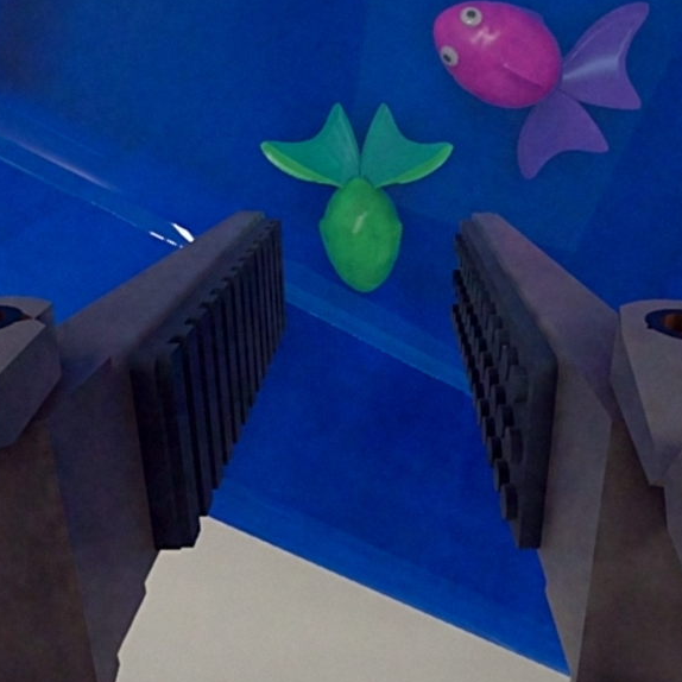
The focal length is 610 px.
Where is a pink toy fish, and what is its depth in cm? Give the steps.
Position in the image: (472, 40)
Edges: (438, 15), (552, 86)
Apparent size = sqrt((552 - 438)**2 + (86 - 15)**2) = 134 px
True size ~ 2.4 cm
Distance from the camera = focal length * true size / apparent size = 610 * 2.4 / 134 = 10.9 cm
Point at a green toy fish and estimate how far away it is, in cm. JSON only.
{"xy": [346, 228], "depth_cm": 12.4}
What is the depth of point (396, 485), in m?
0.12
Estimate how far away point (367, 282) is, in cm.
13.2
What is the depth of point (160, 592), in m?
0.28
